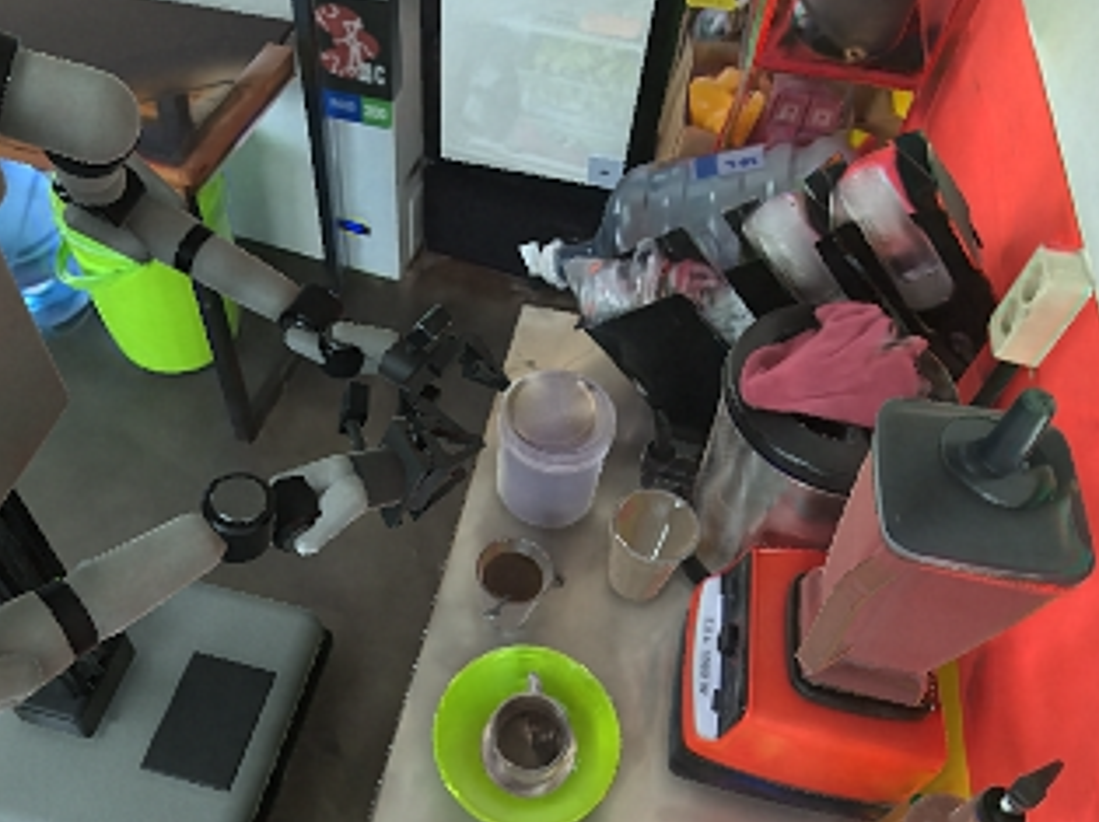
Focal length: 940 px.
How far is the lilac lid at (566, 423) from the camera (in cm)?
101.2
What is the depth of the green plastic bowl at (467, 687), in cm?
89.5
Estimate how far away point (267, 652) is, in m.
1.609
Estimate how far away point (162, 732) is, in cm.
150.9
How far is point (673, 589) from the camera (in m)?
1.061
